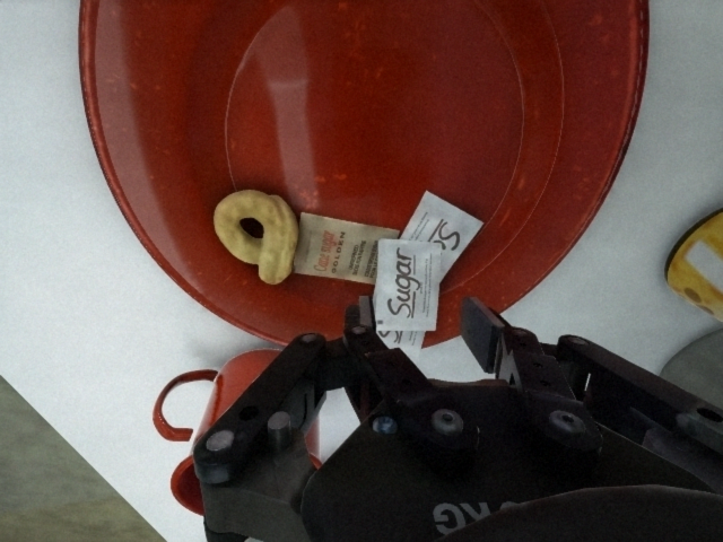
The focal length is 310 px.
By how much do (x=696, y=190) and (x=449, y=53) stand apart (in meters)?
0.193

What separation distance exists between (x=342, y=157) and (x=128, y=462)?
0.343 metres

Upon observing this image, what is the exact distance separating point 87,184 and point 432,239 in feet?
0.632

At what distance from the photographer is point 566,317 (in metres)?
0.256

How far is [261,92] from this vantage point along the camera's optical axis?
5.96 inches

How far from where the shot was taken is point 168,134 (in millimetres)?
144

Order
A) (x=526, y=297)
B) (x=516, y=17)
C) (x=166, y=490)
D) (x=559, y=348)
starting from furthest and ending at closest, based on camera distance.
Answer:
(x=166, y=490)
(x=526, y=297)
(x=516, y=17)
(x=559, y=348)

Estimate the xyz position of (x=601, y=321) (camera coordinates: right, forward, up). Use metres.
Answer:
(0.200, 0.262, -0.042)

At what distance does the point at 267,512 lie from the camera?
6.5 cm

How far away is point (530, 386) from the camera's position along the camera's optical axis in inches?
3.26

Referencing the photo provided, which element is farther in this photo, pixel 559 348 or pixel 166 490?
pixel 166 490

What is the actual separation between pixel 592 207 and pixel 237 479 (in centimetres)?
21.1

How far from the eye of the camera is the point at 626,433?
9.5 centimetres

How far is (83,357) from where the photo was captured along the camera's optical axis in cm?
22.6

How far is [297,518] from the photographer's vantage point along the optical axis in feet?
0.208

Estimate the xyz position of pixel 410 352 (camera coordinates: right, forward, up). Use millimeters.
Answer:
(35, 221, -58)

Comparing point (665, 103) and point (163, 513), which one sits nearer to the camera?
point (665, 103)
